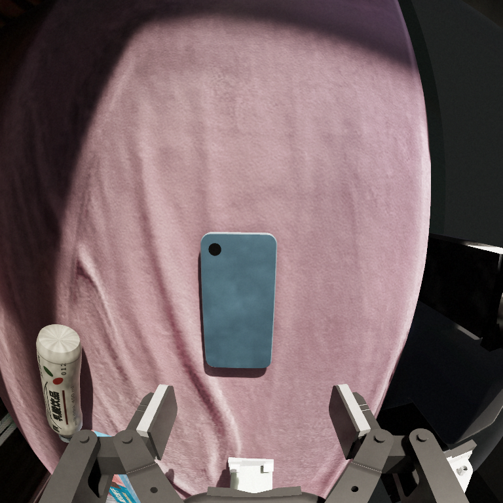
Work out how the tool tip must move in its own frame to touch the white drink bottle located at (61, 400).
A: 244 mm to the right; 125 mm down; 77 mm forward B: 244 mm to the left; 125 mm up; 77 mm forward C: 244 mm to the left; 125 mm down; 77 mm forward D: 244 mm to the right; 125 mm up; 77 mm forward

C

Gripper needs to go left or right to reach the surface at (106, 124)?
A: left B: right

A

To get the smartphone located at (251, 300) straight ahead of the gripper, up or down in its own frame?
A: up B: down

A

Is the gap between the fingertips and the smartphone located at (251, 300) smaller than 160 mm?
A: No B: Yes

B

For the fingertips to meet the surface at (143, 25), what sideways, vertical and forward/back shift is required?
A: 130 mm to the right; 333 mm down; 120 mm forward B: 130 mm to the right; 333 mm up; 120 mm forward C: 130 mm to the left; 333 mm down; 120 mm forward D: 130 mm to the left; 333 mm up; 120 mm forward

D

